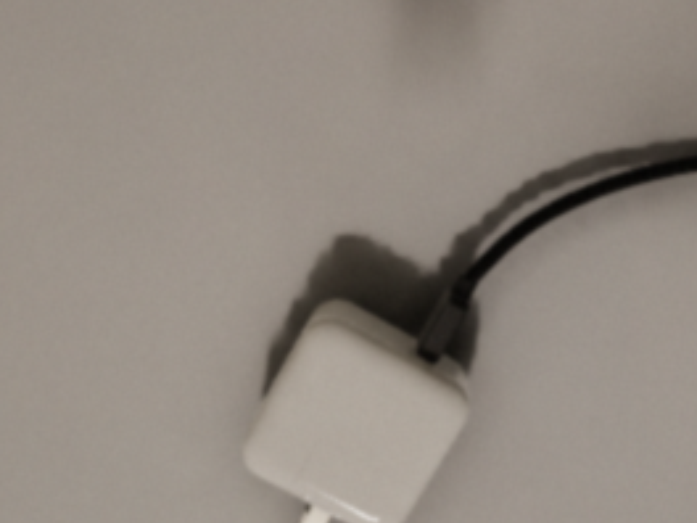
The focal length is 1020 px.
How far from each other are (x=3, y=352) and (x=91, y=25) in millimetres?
88

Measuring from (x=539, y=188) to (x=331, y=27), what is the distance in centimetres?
6.5

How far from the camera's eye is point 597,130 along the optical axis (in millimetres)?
255

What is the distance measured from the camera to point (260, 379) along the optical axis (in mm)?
273

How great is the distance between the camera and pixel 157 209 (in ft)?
0.877

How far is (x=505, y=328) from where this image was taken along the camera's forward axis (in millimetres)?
266

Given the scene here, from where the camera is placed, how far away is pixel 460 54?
255mm

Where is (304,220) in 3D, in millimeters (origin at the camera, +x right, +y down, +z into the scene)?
(-11, -10, 265)

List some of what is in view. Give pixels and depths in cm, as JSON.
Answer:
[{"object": "black charging cable", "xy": [584, 196], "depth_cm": 24.7}, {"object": "white charger", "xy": [384, 426], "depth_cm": 24.3}]

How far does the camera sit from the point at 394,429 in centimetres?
24.3

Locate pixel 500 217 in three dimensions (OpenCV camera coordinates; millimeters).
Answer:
(39, -11, 261)

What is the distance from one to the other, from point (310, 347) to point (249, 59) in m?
0.074

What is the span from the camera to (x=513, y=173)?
10.18 inches

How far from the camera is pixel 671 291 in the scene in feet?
0.855
